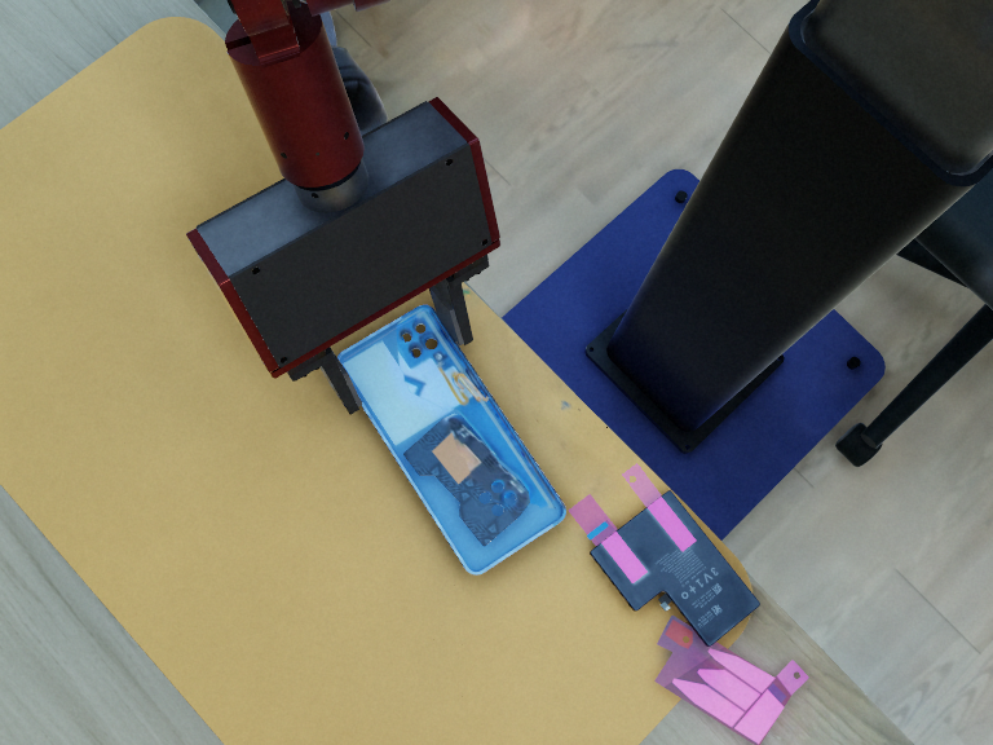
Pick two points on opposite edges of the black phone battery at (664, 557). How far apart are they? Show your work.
Physical size ≈ 6.6 cm
Edge pixels: (620, 593), (701, 529)
Size in the image = √((701 − 620)² + (593 − 529)²) = 103 px
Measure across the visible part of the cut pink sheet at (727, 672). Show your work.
Physical size ≈ 8.4 cm
Edge pixels: (663, 632), (783, 708)
Size in the image = √((783 − 663)² + (708 − 632)²) = 142 px
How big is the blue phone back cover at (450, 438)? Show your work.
Physical size ≈ 16.4 cm
Edge pixels: (378, 329), (522, 548)
Size in the image = √((522 − 378)² + (548 − 329)²) = 262 px
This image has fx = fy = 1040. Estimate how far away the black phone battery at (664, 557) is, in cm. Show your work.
Depth = focal length × physical size / size in the image = 1040 × 6.6 / 103 = 66.6 cm
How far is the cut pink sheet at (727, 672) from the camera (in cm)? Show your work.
Depth = focal length × physical size / size in the image = 1040 × 8.4 / 142 = 61.5 cm
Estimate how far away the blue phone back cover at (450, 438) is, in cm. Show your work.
Depth = focal length × physical size / size in the image = 1040 × 16.4 / 262 = 65.1 cm
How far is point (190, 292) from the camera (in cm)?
67.5
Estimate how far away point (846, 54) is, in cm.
67.8
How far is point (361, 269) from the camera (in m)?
0.543
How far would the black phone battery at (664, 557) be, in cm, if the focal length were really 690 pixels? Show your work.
Depth = focal length × physical size / size in the image = 690 × 6.6 / 103 = 44.2 cm
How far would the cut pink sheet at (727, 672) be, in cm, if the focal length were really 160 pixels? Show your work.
Depth = focal length × physical size / size in the image = 160 × 8.4 / 142 = 9.5 cm
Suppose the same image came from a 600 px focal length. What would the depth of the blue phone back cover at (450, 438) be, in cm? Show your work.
Depth = focal length × physical size / size in the image = 600 × 16.4 / 262 = 37.6 cm
